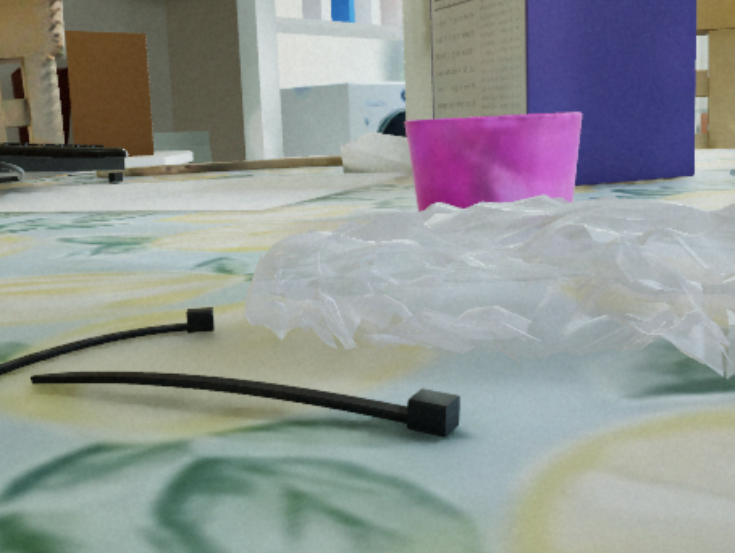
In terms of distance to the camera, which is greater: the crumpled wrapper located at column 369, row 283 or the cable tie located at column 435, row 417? crumpled wrapper
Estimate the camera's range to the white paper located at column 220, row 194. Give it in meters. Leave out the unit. 0.455
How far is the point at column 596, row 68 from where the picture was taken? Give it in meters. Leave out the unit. 0.417
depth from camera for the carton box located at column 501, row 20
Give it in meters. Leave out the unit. 0.417
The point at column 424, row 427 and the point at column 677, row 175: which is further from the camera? point at column 677, row 175
